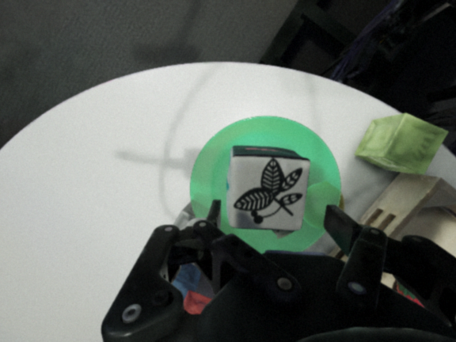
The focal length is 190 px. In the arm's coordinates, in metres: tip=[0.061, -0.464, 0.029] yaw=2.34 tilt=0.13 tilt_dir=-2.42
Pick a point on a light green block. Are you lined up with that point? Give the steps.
Light green block: at (382, 136)
Spot straight below the gripper: (267, 199)
Error right in the picture ≈ 0.145 m
Error up in the picture ≈ 0.068 m
Picture right, in the arm's axes = (cos(yaw), sin(yaw)) = (cos(2.34), sin(2.34)) = (-0.696, 0.718)
Picture up, in the arm's axes = (-sin(yaw), cos(yaw)) = (-0.718, -0.696)
Move = error right × picture right + error up × picture up = 0.145 × (-0.696, 0.718) + 0.068 × (-0.718, -0.696) = (-0.150, 0.057) m
New position = tip + move = (0.061, -0.464) + (-0.150, 0.057) = (-0.089, -0.407) m
Distance to move = √((-0.150)² + 0.057²) = 0.160 m
Lined up (within 0.02 m)? 0.160 ≥ 0.02, so no
